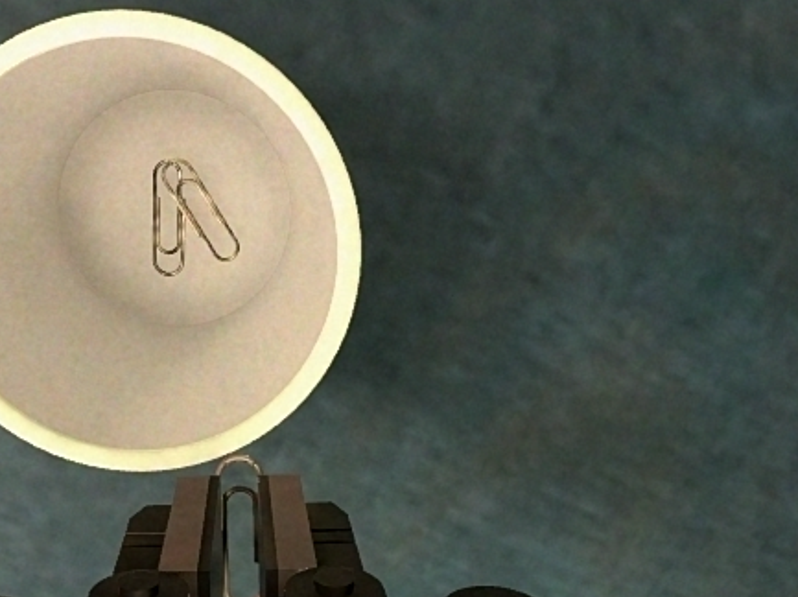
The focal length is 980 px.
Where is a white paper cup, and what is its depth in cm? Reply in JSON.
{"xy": [72, 135], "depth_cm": 22.8}
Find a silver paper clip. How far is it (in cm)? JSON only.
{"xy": [155, 223], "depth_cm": 24.0}
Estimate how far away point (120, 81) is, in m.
0.208
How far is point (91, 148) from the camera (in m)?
0.235
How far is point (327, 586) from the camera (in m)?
0.115
